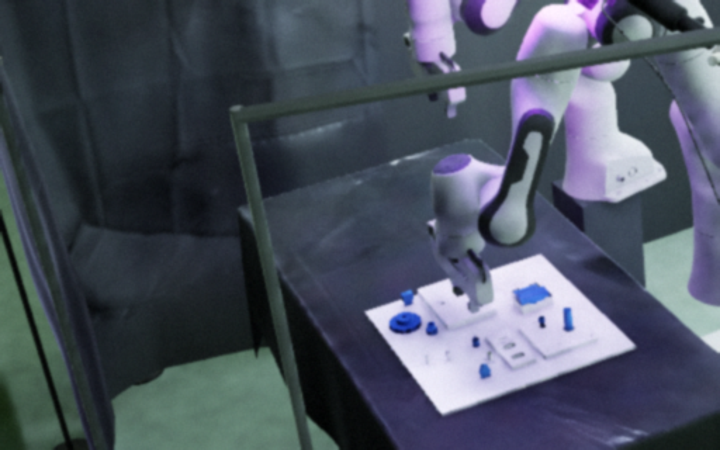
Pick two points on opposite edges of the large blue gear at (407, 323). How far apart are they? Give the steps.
Actual span ≈ 6.1 cm
Opposite edges: (389, 323), (421, 323)
Span in the image = 421 - 389 = 32 px
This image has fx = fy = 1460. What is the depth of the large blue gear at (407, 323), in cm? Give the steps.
Depth = focal length * actual span / span in the image = 1460 * 6.1 / 32 = 278.3 cm
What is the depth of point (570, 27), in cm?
242.6
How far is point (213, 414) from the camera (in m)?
3.934
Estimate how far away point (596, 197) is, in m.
3.132
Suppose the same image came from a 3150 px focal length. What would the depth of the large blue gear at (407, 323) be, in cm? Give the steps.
Depth = focal length * actual span / span in the image = 3150 * 6.1 / 32 = 600.5 cm
